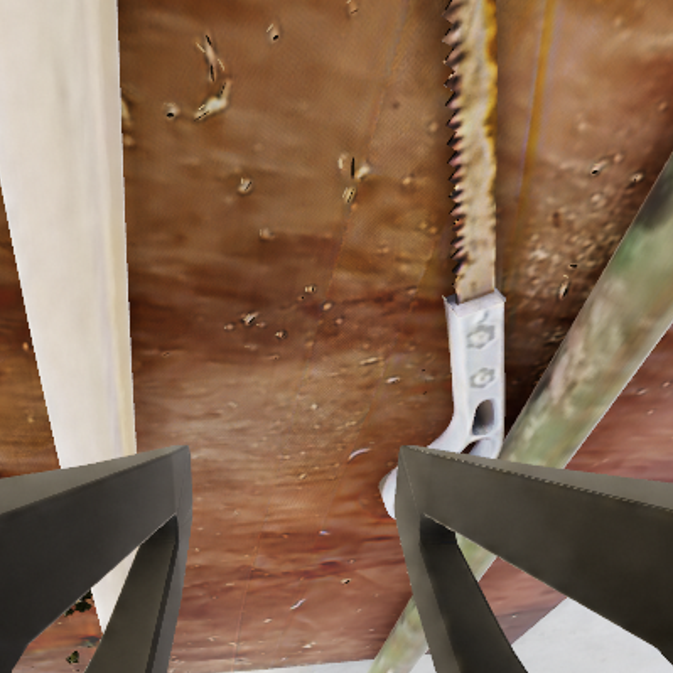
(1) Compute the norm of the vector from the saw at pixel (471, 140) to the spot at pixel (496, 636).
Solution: A straight line from the saw at pixel (471, 140) to the spot at pixel (496, 636) would be 13 cm long.
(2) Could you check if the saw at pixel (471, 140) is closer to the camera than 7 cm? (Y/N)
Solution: N
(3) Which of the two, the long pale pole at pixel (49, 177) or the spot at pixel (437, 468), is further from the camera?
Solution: Out of the long pale pole at pixel (49, 177) and the spot at pixel (437, 468), the one further from the camera is the long pale pole at pixel (49, 177).
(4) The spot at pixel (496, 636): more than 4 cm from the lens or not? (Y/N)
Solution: Y
